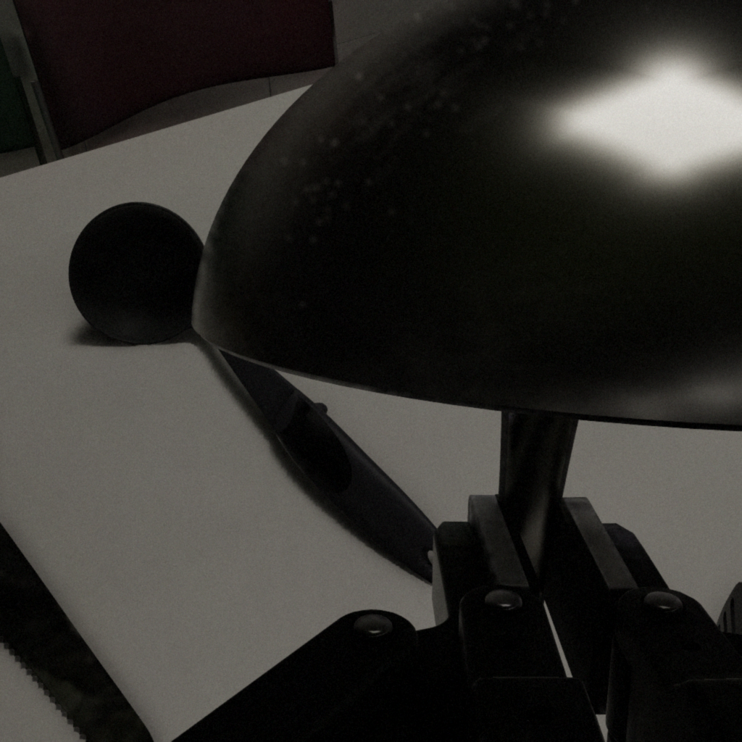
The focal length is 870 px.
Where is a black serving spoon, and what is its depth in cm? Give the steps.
Position in the image: (129, 248)
Opposite edges: (124, 342), (144, 202)
Span in the image = sqrt((144 - 124)**2 + (342 - 202)**2) = 141 px
True span ~ 9.4 cm
Depth = focal length * true span / span in the image = 870 * 9.4 / 141 = 58.0 cm
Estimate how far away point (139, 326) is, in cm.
58.5
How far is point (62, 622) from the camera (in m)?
0.415
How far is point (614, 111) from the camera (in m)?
0.055
